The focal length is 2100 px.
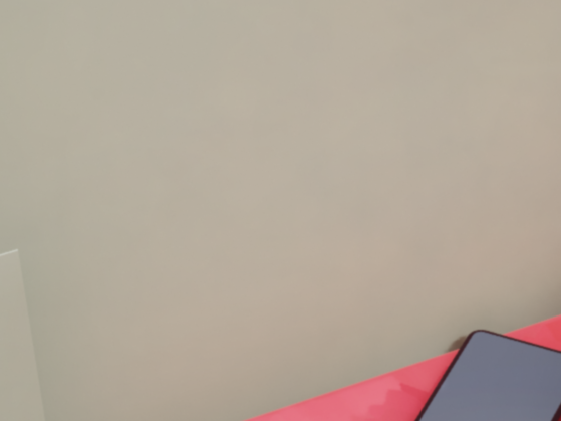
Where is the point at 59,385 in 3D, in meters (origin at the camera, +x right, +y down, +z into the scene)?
(-0.120, 0.095, 1.150)

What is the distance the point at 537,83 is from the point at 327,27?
0.480 feet

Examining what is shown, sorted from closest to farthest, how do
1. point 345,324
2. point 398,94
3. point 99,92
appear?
point 99,92
point 398,94
point 345,324

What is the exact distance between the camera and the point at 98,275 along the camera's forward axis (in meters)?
1.12

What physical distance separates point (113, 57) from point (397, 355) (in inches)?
11.81

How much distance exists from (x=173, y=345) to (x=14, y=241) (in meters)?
0.13

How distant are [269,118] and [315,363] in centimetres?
18.2

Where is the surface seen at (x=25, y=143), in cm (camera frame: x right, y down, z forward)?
(-12.7, -3.3, 105.0)

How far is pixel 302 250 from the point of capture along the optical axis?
1.17 m

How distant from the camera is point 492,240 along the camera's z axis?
1222 millimetres

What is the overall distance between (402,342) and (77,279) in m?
0.22

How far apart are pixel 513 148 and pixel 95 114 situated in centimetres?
26.0

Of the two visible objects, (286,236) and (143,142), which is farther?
(286,236)

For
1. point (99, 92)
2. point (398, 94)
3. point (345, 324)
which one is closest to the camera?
point (99, 92)

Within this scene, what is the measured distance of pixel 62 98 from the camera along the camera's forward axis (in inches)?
41.10

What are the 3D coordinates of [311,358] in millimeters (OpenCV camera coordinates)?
(18, 86, 1217)

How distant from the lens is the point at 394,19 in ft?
3.61

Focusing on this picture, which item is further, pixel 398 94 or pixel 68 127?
pixel 398 94

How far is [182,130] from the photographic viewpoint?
3.559 ft

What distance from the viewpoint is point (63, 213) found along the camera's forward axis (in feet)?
3.56

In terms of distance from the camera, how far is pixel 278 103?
1.10 meters

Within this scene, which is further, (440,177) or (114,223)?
(440,177)

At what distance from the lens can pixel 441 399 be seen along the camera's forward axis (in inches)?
46.38
